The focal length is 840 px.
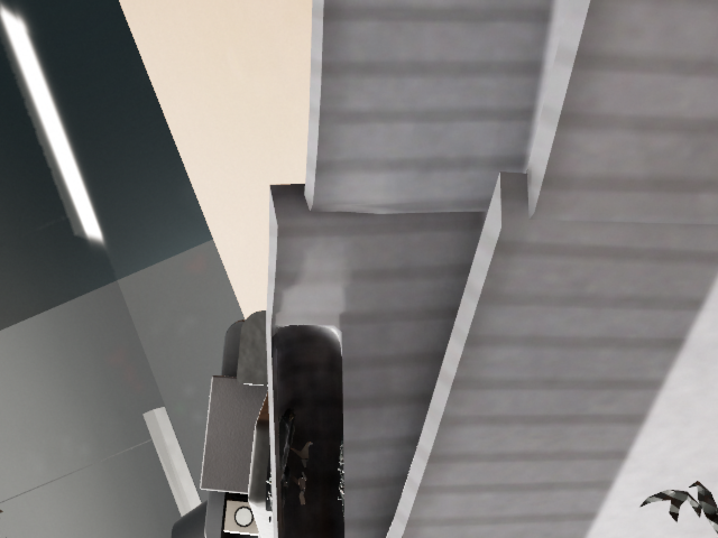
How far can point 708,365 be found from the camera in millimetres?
116

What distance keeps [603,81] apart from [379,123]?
0.037 meters

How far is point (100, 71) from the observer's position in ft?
4.367

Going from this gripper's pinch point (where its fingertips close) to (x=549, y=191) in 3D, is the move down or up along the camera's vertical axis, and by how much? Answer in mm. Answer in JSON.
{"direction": "up", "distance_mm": 40}

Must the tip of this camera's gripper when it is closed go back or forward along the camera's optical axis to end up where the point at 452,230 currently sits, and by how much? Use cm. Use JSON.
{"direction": "forward", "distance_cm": 2.5}

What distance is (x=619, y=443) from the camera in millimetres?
122

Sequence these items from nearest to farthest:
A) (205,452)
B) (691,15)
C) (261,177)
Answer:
1. (691,15)
2. (205,452)
3. (261,177)

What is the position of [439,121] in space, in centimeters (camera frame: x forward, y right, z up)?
(11.8, 1.1, 2.1)

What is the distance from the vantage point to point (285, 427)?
146 millimetres

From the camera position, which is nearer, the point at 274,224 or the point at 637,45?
the point at 637,45

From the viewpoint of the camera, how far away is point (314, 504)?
15.2cm

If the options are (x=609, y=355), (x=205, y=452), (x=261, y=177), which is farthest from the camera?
(x=261, y=177)

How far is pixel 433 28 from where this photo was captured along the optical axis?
0.111 meters

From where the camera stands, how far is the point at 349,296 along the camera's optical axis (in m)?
0.128

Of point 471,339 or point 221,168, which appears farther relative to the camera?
point 221,168

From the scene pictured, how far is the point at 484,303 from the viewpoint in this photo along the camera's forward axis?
0.101 metres

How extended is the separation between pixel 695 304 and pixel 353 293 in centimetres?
4.9

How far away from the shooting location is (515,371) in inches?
4.30

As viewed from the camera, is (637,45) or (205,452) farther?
(205,452)

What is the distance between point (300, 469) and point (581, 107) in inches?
3.57

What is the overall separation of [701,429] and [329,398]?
0.207 ft

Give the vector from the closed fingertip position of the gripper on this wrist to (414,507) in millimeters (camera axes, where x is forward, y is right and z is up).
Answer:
(19, 9, -4)

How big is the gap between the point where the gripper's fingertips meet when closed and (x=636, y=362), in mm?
43

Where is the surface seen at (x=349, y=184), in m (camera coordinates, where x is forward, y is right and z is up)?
(0.121, -0.001, 0.012)

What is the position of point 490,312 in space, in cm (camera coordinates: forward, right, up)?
(10.2, 1.6, -0.5)

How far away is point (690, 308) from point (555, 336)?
18mm
